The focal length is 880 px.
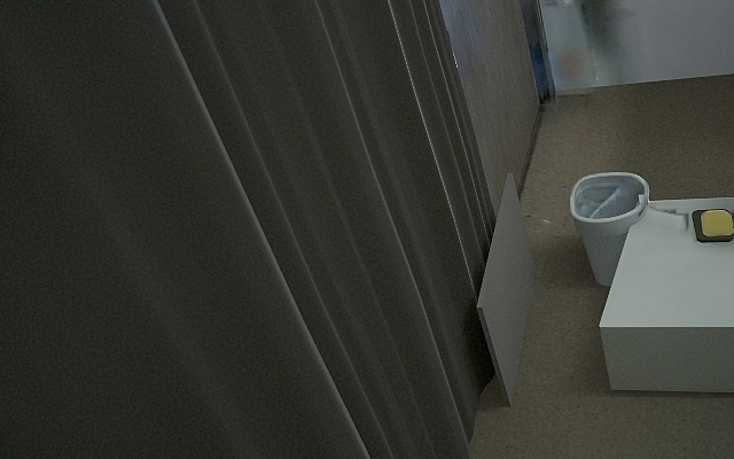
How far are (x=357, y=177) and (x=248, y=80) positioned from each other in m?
0.43

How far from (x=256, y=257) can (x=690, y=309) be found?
1405mm

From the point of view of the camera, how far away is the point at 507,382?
2.59 meters

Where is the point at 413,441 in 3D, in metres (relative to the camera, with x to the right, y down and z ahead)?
(0.112, 0.508, 2.125)

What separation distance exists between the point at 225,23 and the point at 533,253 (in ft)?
6.32

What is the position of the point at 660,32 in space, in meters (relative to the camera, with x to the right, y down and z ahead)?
(1.176, -0.790, 3.552)

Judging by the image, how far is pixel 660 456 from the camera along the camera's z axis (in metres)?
2.35

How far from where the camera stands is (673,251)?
253.3 cm

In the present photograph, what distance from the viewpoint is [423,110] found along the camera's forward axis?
2.27m

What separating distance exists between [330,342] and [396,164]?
0.55m

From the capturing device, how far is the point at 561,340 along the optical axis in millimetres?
2756

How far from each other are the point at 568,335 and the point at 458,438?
1.909ft

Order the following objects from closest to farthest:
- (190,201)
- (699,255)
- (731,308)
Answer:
1. (190,201)
2. (731,308)
3. (699,255)

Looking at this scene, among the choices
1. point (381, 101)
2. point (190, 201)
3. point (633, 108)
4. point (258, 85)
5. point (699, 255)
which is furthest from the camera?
point (633, 108)

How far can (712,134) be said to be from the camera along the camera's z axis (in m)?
3.32

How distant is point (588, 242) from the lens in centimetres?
275.6

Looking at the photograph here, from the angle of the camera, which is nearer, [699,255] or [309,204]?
[309,204]

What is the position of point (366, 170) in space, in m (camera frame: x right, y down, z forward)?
(-0.001, -0.125, 1.876)

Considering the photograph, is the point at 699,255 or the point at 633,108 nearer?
the point at 699,255

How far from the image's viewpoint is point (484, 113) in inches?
117.70

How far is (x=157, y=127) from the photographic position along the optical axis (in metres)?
1.20

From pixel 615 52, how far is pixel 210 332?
2.79 meters

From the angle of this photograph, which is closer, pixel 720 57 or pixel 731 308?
pixel 731 308
